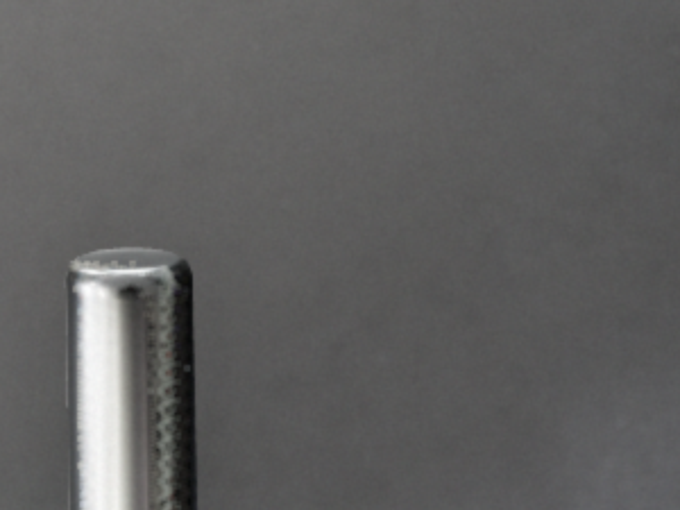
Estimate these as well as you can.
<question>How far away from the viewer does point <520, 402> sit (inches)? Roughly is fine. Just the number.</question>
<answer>8</answer>
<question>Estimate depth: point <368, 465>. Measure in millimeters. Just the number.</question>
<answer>208</answer>
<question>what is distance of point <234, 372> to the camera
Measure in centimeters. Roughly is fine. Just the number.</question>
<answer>21</answer>
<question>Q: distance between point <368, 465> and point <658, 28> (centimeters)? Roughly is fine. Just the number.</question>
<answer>7</answer>
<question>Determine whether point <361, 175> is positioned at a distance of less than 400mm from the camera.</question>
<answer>yes</answer>
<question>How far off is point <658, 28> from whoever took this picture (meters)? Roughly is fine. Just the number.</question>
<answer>0.23</answer>
